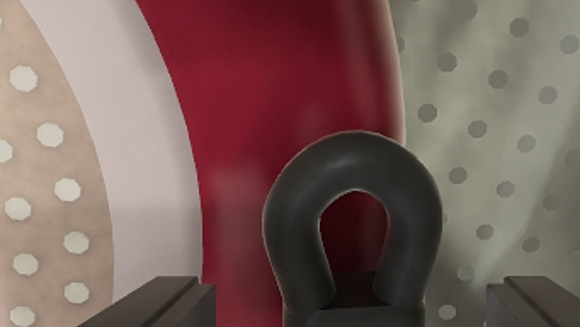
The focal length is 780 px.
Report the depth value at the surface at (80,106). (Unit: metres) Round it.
0.12 metres

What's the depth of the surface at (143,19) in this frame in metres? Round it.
0.12 metres

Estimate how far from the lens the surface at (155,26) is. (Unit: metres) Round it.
0.12 metres

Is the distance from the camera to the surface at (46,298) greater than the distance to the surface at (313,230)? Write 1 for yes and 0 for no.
1

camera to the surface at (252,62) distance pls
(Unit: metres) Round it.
0.12 metres

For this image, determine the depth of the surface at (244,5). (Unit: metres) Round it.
0.12 metres

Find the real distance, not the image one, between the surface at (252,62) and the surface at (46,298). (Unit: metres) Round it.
0.05 metres

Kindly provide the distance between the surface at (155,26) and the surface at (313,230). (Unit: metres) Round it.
0.04 metres

